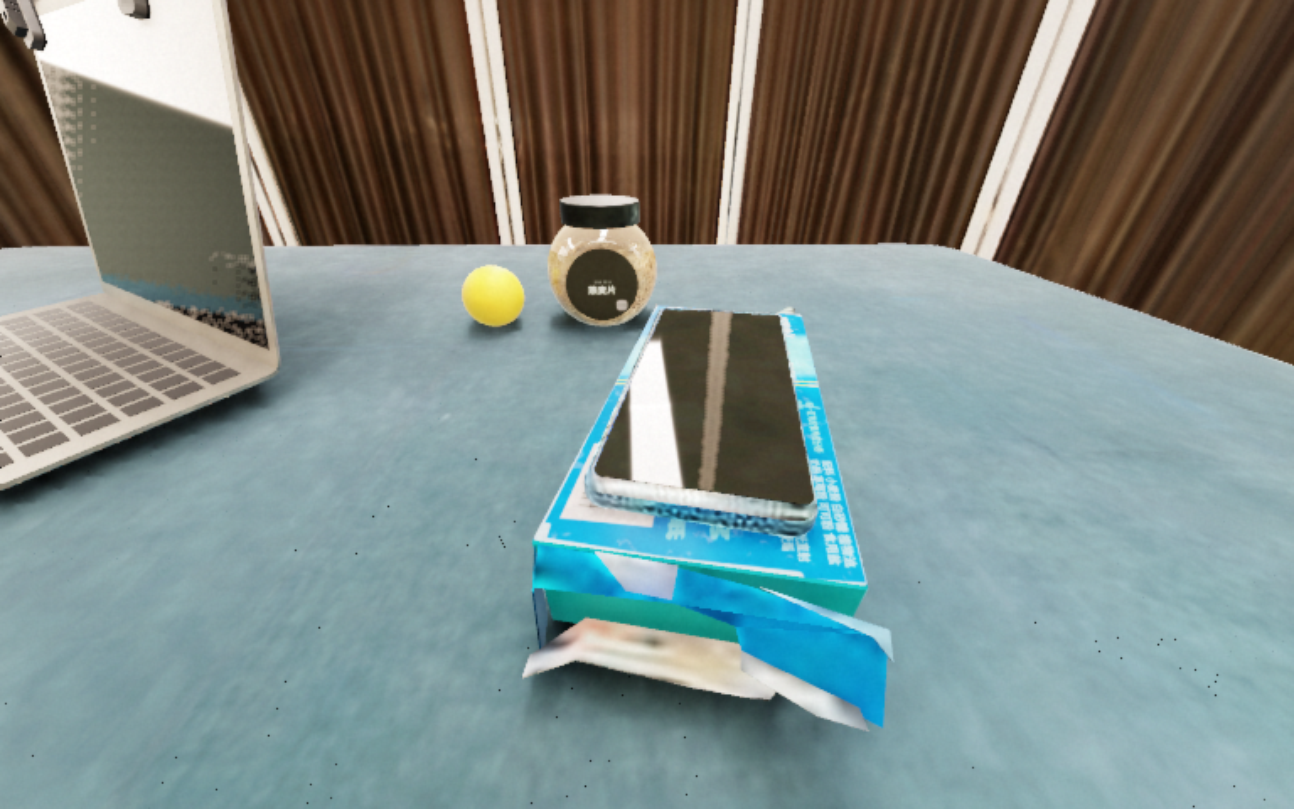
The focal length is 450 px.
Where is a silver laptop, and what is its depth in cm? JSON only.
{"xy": [184, 172], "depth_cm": 27.2}
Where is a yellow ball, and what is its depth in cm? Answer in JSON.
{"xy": [492, 299], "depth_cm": 35.6}
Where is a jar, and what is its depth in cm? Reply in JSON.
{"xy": [604, 285], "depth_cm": 36.1}
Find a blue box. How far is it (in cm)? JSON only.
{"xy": [759, 629], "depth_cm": 11.3}
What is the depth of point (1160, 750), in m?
0.125
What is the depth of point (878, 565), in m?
0.177
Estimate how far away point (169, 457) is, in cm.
23.1
